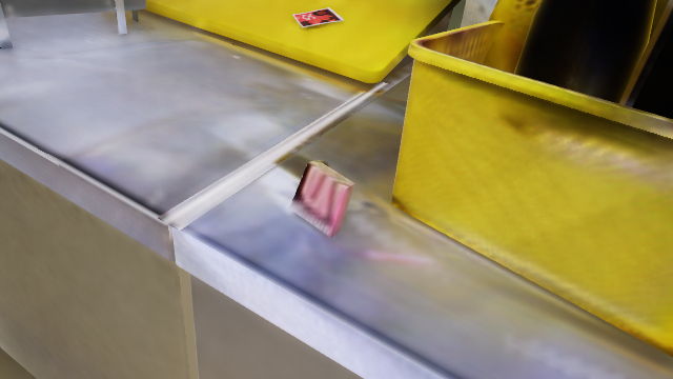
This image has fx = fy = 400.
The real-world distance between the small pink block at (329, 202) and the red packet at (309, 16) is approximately four hundred nineteen millimetres.
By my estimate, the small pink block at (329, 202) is two hundred ninety-six millimetres from the camera.
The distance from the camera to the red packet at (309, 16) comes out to six hundred thirteen millimetres.
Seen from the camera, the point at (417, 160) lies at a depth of two hundred ninety-eight millimetres.
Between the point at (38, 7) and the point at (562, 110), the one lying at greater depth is the point at (38, 7).
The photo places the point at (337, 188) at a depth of two hundred ninety-five millimetres.
